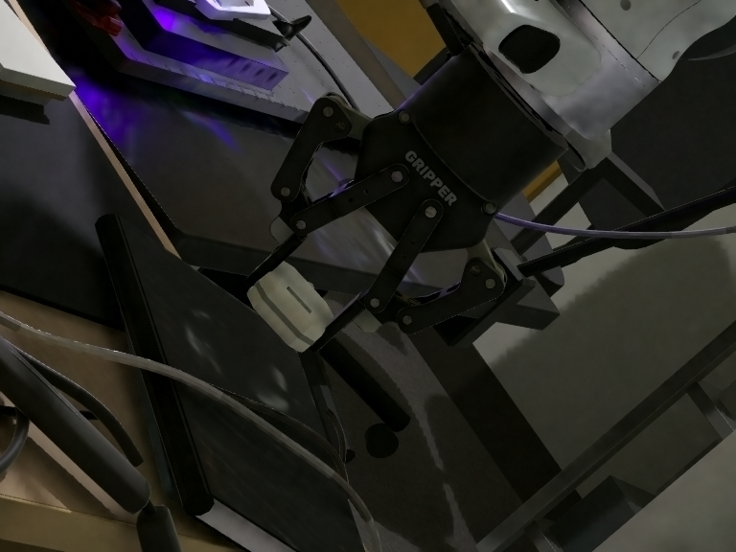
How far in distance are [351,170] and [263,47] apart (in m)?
0.179

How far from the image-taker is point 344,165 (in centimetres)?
195.0

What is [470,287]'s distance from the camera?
3.886 ft

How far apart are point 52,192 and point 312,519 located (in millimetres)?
241

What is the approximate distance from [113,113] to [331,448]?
16.97 inches

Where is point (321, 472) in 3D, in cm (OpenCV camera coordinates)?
(-2.4, 10.2, 118.7)

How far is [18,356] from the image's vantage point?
39.21 inches

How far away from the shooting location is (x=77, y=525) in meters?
0.995

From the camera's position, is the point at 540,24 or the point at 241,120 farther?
the point at 241,120

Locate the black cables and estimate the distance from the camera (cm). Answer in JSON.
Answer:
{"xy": [116, 425], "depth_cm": 105.4}

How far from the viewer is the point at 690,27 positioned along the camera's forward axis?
1.133 metres

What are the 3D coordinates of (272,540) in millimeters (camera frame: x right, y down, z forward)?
(-45, 125, 1088)

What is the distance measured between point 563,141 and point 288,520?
0.243m

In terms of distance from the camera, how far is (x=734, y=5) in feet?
3.714

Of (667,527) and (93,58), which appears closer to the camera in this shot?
(667,527)

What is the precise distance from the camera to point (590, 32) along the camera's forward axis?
3.678ft

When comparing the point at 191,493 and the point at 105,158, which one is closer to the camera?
the point at 191,493

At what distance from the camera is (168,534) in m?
1.009
